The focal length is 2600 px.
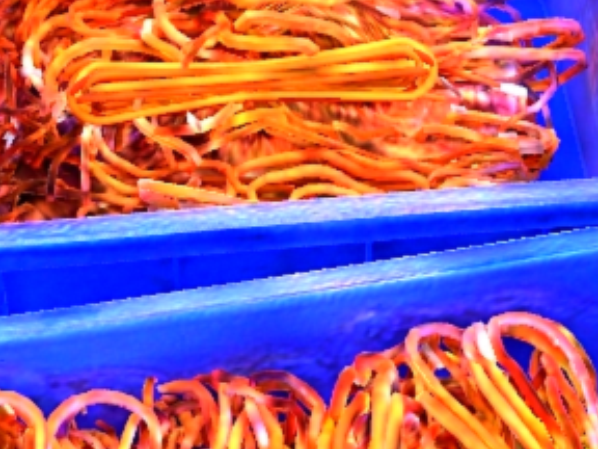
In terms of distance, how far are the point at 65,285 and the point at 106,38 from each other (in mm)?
139

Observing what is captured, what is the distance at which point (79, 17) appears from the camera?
141.9 cm

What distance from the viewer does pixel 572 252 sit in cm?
129.7

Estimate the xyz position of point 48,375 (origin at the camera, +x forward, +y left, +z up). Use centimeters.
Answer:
(128.8, 12.4, -7.5)

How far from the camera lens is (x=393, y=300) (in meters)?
1.30

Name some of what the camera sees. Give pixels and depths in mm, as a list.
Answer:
- hank (302, 129): 1393 mm

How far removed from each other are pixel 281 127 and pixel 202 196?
8.2 centimetres

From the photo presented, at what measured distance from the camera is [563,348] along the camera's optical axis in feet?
4.22

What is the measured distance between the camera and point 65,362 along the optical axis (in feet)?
4.21

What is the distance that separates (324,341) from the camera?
131.0cm

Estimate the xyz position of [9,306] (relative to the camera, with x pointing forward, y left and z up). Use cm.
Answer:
(135.6, 15.1, -4.3)

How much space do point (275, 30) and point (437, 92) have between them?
10.5 cm

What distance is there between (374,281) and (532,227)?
3.97 inches

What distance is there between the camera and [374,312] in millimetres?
1301

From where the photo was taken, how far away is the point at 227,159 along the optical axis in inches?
55.63
